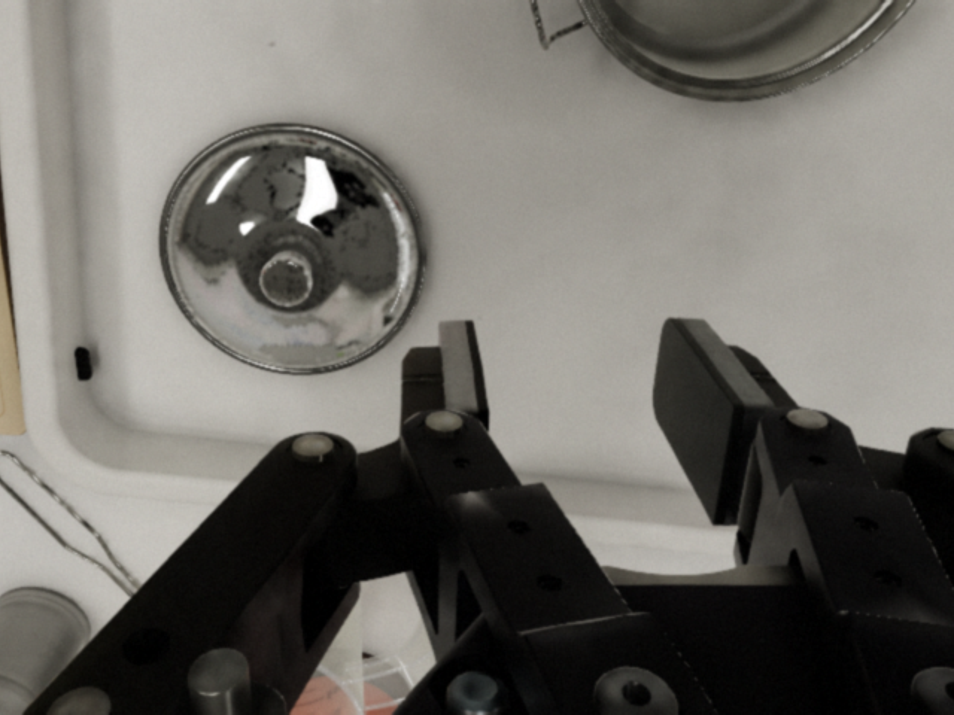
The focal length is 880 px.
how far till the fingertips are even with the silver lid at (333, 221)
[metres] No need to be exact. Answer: 0.13 metres more.
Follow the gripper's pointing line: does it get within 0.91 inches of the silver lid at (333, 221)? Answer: no
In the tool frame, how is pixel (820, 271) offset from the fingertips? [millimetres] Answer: Using the gripper's own axes, the move from the fingertips to pixel (820, 271) is 116 millimetres to the right, 31 millimetres down and 134 millimetres forward.
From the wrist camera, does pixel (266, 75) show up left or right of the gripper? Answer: Going by the photo, left.
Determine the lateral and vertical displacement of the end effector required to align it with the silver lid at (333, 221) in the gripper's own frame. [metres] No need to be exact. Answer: You'd move 0.05 metres to the left and 0.01 metres down.
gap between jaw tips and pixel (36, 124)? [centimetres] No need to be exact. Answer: It measures 18 centimetres.
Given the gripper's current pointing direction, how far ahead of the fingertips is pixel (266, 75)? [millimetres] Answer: Pixel (266, 75): 139 millimetres.
